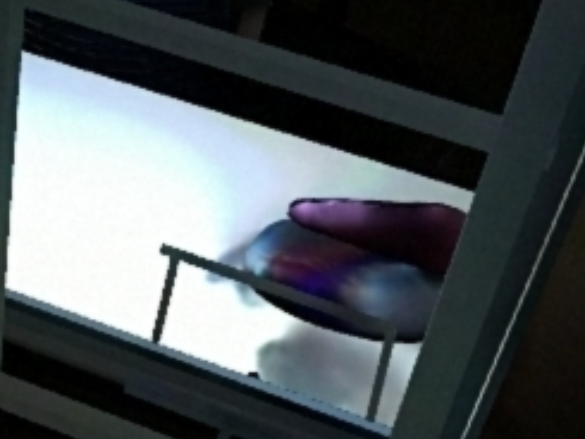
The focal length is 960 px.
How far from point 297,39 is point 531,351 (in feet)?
4.96

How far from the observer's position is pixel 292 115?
2.56 meters

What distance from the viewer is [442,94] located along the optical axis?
9.908 ft

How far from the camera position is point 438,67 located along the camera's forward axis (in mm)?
3147

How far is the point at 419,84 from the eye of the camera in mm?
3043

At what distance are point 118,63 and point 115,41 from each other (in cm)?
4.7

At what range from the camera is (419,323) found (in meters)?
1.10

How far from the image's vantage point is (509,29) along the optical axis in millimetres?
3448

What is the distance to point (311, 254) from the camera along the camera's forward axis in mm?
1145

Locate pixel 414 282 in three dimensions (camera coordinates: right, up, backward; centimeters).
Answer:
(14.2, -7.4, -113.8)

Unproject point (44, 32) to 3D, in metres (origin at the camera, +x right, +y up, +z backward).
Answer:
(-0.450, 0.339, -1.718)

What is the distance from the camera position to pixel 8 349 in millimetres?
1902

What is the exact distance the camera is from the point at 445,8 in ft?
11.49

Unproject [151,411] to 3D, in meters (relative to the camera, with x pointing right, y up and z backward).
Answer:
(-0.274, -0.372, -1.873)
